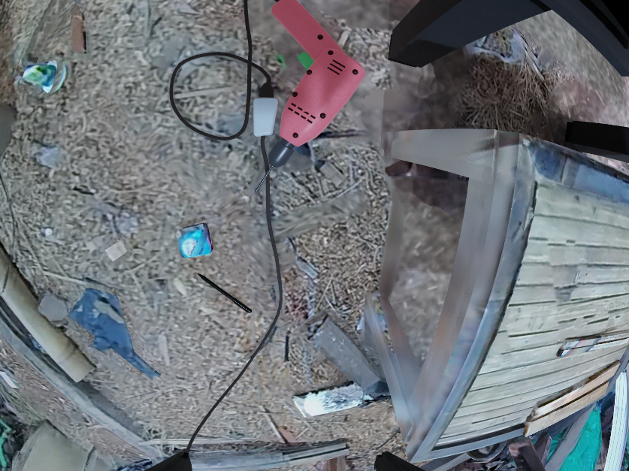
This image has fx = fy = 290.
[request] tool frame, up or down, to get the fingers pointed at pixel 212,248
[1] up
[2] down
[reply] [1] up
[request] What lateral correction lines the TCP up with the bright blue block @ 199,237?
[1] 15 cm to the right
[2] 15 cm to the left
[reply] [2] 15 cm to the left
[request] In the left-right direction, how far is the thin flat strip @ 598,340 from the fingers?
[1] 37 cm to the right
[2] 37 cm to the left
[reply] [1] 37 cm to the right
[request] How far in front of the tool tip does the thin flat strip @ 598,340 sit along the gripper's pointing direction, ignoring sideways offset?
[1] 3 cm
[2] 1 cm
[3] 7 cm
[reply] [3] 7 cm
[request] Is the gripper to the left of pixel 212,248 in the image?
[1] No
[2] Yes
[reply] [1] No
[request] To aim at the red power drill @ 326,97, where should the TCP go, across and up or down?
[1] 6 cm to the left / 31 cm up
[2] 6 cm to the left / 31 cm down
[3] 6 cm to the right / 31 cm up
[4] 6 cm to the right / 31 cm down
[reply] [3] 6 cm to the right / 31 cm up
